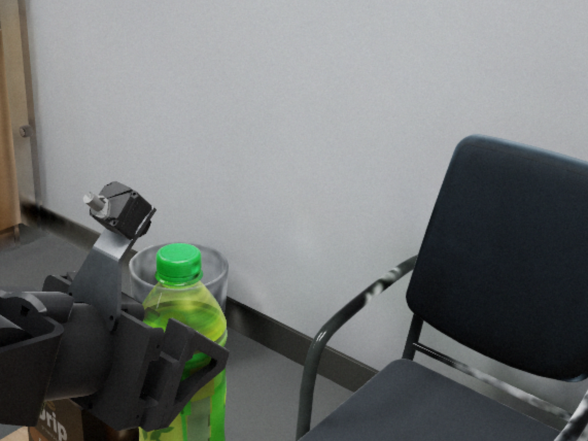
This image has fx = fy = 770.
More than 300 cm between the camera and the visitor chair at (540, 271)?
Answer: No.
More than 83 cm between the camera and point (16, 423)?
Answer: No.
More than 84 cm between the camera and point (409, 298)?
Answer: Yes.
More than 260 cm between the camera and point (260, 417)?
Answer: No.
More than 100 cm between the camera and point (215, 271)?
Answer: Yes.
